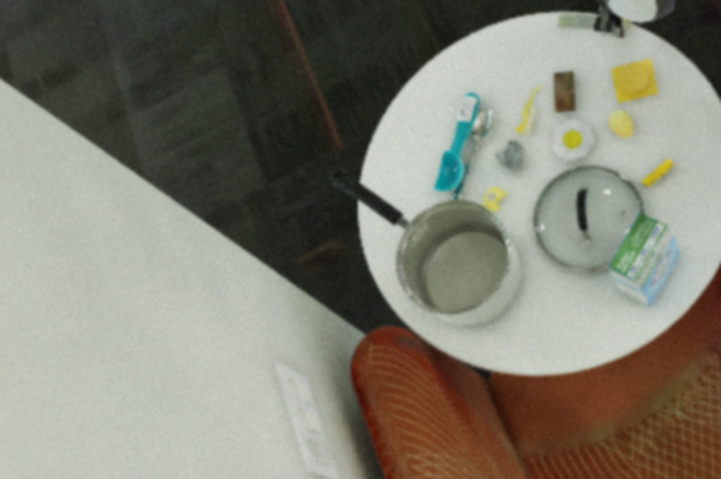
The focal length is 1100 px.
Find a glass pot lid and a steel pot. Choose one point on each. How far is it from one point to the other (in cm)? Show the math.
Glass pot lid: at (565, 233), depth ~ 165.5 cm
Steel pot: at (458, 244), depth ~ 173.0 cm
Offset in the image plane ~ 15.8 cm
Depth offset = 173.0 - 165.5 = 7.5 cm
Total distance = sqrt(offset in the image plane**2 + depth offset**2) = sqrt(15.8**2 + 7.5**2) = 17.5 cm
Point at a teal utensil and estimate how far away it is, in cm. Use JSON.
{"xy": [449, 184], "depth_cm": 177.6}
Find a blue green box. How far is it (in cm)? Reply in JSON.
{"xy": [649, 242], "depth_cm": 151.1}
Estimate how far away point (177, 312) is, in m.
1.279
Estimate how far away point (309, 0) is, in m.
2.936
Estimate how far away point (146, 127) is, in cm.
294.7
